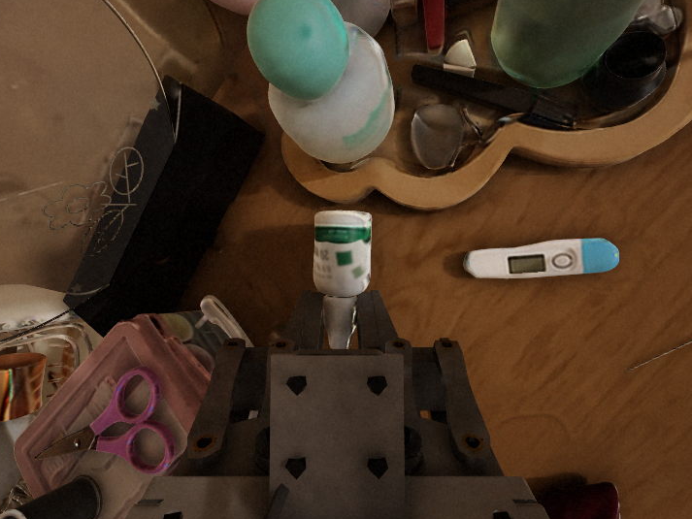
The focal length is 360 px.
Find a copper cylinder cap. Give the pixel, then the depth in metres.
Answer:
[18,386], 0.237 metres

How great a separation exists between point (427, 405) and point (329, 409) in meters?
0.09

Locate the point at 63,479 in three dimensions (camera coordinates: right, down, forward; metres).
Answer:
(-0.156, 0.122, 0.197)

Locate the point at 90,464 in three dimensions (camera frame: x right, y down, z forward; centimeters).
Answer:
(-13.6, 10.9, 19.1)

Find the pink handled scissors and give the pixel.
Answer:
(125, 447)

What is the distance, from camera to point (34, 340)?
0.731 ft

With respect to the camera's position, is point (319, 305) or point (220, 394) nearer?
point (220, 394)

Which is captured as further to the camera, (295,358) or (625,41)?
(625,41)

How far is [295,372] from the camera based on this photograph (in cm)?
7.4

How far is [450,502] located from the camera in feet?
0.26

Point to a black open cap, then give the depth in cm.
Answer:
(642, 69), 18.9 cm

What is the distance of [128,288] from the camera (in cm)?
22.7

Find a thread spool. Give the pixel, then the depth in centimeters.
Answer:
(72, 502), 17.5 centimeters

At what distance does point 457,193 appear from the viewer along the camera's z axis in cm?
20.4

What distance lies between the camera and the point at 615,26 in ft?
0.50

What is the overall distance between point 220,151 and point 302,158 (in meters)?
0.05

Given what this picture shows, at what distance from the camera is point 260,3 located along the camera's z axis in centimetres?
11.8

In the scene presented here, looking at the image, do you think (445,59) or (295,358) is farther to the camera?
(445,59)

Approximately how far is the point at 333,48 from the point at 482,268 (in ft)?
0.46

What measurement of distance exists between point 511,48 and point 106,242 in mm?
244

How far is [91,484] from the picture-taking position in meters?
0.19
